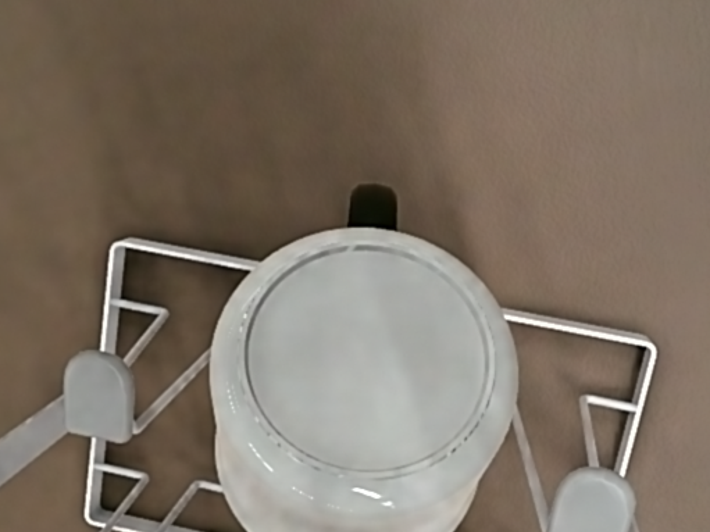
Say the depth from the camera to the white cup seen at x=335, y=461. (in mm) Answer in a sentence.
From the lens, the white cup seen at x=335, y=461 is about 243 millimetres away.

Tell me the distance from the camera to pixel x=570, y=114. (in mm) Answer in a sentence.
Seen from the camera, pixel x=570, y=114 lies at a depth of 380 millimetres.

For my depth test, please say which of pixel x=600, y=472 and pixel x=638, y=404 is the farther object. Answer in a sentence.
From the camera's viewpoint, the farther of pixel x=600, y=472 and pixel x=638, y=404 is pixel x=638, y=404.

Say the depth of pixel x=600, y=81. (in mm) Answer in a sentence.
Relative to the camera, pixel x=600, y=81 sits at a depth of 377 millimetres.

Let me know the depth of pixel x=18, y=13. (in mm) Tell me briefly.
From the lens, pixel x=18, y=13 is about 404 millimetres away.

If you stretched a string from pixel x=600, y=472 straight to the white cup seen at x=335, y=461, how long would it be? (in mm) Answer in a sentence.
Taking depth into account, pixel x=600, y=472 and the white cup seen at x=335, y=461 are 67 millimetres apart.

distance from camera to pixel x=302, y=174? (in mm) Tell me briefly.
Pixel x=302, y=174 sits 398 millimetres from the camera.

